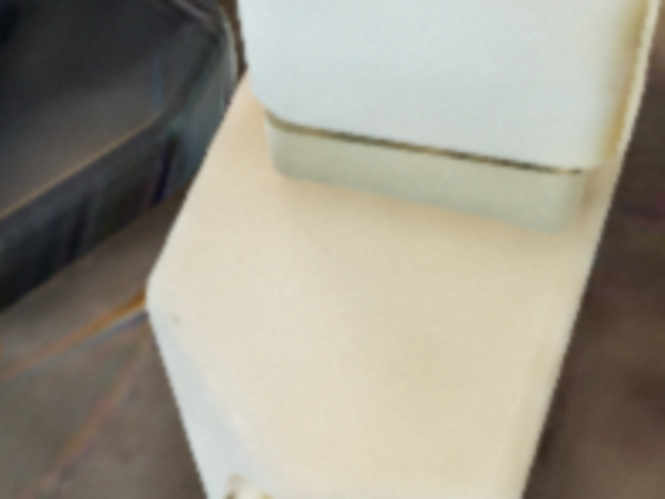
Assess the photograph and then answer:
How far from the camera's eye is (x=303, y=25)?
62 mm

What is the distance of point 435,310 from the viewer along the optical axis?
0.072 metres

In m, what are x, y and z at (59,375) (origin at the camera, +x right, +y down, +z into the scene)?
(-0.033, 0.014, 0.097)

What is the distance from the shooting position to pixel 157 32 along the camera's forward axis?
118 mm

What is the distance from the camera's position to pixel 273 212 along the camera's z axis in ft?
0.250

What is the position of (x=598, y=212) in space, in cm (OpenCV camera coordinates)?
(2.8, -0.4, 7.6)

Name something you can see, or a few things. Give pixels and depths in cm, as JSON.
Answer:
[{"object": "white plug adapter", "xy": [402, 378], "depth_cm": 7.0}]

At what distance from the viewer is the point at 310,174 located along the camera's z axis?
0.077 m

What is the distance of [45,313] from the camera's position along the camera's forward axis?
0.338 feet

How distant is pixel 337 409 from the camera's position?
6.9 centimetres

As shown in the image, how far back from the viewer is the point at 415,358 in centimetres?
7.0
